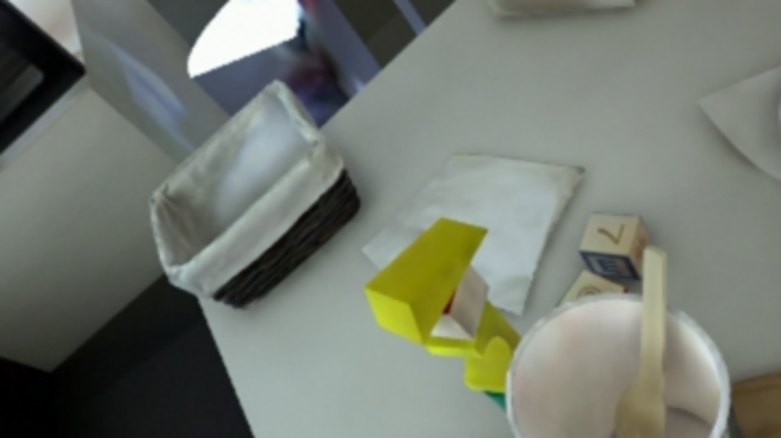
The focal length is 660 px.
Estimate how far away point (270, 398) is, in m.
0.544
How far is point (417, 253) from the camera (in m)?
0.316
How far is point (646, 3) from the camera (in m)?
0.536
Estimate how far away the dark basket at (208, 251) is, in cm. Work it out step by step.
Actual span ≈ 17.7 cm
Opposite edges: (168, 279), (325, 138)
Span in pixels = √((325 − 168)² + (279 − 138)²) = 211 px
Depth = focal length × actual span ÷ span in pixels = 660 × 17.7 ÷ 211 = 55.4 cm
